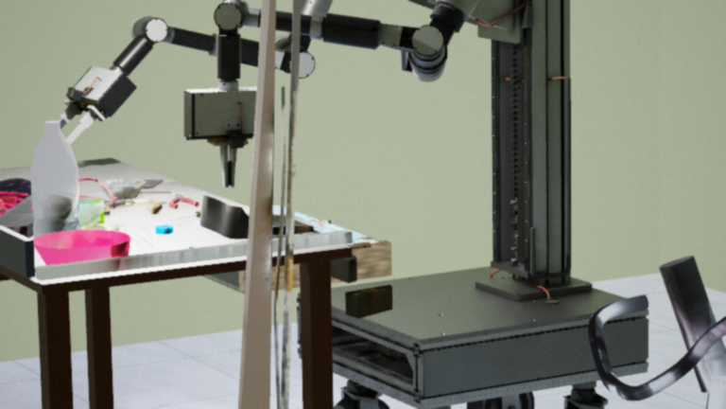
Is the gap between the camera and the grey plastic bottle @ (59, 206) smaller than 1.8 m? -> no
How far is pixel (522, 39) from where the picture was taken? Answer in m. -> 5.05 m
If I drew a straight line from the grey plastic bottle @ (59, 206) to pixel (468, 296), how long would it be? Answer in m. -> 1.15 m
Camera-to-large black block @ (236, 219) range? Answer in m. -> 4.28 m
Please report the distance between the lens and pixel (542, 103). Answer in m. -> 5.00 m
What distance separates pixel (522, 39) from the large black block @ (236, 219)? Answer in m. -> 1.01 m
Range to pixel (509, 90)? Answer in m. -> 5.10 m
